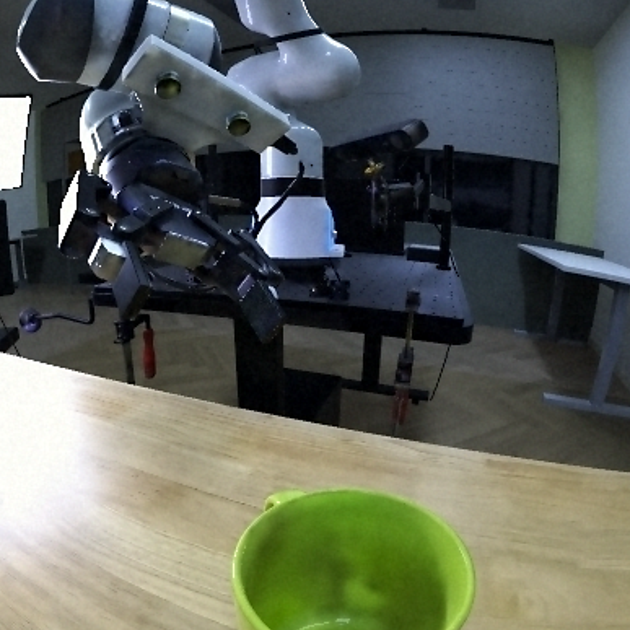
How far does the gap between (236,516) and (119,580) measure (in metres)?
0.10

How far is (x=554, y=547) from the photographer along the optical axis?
23.4 cm

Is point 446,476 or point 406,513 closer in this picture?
point 406,513

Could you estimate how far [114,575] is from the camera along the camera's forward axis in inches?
7.80

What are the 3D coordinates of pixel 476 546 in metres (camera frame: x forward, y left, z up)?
(0.243, -0.116, -0.154)

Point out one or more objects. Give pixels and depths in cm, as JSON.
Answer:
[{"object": "lime-green mug", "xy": [371, 583], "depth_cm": 17.1}]

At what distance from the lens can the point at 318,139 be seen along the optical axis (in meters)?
0.69

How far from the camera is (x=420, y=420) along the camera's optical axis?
178.6cm

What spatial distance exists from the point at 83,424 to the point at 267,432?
0.19m

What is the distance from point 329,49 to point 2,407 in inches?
27.54

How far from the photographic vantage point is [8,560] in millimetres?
186

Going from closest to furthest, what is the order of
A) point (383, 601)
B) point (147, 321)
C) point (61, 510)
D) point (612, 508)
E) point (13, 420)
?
point (383, 601), point (61, 510), point (612, 508), point (13, 420), point (147, 321)

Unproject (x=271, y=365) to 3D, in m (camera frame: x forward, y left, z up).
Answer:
(0.700, 0.074, -0.085)

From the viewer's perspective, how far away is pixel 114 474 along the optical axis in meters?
0.30

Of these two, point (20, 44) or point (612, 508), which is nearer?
point (20, 44)

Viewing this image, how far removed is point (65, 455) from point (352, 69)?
675 millimetres

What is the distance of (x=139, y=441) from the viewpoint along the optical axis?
0.35 m

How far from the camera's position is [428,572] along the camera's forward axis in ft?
0.48
